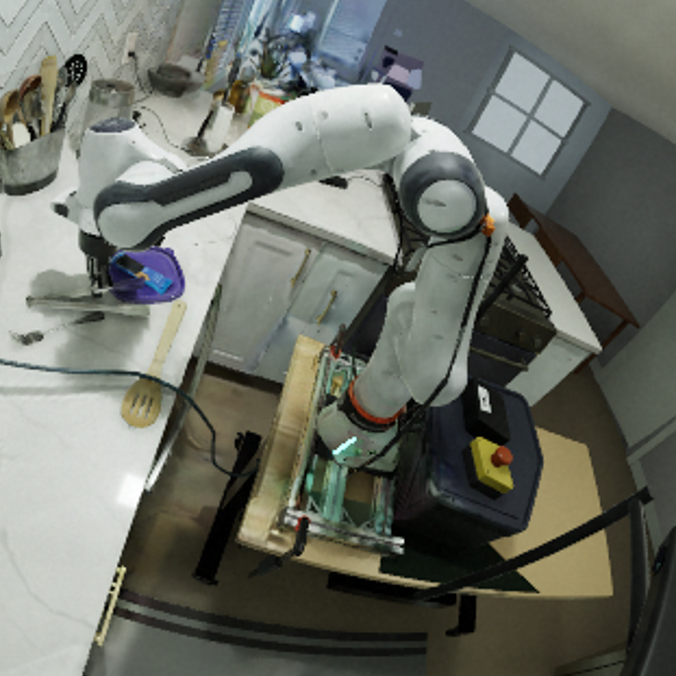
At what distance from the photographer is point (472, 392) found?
36.48 inches

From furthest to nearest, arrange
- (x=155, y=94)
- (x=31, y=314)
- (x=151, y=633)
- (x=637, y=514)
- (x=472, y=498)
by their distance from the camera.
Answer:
(x=155, y=94), (x=151, y=633), (x=472, y=498), (x=31, y=314), (x=637, y=514)

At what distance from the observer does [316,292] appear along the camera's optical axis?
1432 millimetres

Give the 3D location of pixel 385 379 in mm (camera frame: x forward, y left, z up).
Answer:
(785, -91, -79)

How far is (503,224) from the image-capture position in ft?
1.714

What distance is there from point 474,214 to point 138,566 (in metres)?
1.409

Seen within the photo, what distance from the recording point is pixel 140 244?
1.519 feet

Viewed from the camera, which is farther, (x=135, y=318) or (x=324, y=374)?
(x=324, y=374)

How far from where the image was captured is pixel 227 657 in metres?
1.079

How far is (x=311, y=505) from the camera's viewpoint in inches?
32.14

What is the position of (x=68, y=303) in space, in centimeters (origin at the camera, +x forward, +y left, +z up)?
(62.8, 47.8, 5.1)

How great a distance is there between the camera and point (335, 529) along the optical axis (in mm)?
804

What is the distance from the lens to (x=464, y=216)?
1.441 feet

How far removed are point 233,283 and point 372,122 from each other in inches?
41.77

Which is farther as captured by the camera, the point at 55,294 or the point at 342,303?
the point at 342,303

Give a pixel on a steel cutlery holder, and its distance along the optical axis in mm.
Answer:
(38, 170), 733 mm

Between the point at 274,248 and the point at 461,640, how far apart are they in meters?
1.814

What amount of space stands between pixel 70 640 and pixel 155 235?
1.762 ft
